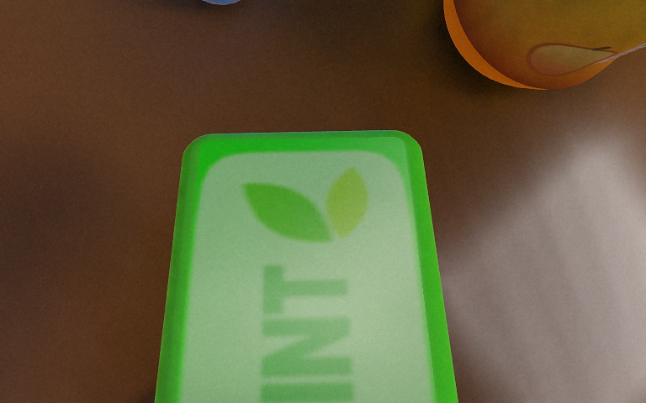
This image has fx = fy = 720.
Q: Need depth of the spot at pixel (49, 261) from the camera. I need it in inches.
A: 8.7 inches
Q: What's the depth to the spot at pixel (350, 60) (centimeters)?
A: 25.0 centimeters
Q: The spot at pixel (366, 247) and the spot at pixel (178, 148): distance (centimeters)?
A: 12.4 centimeters
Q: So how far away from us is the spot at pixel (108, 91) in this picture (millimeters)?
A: 229 millimeters
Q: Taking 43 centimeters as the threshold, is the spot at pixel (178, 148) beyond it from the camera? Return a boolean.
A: False
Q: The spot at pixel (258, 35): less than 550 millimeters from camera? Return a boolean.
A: True
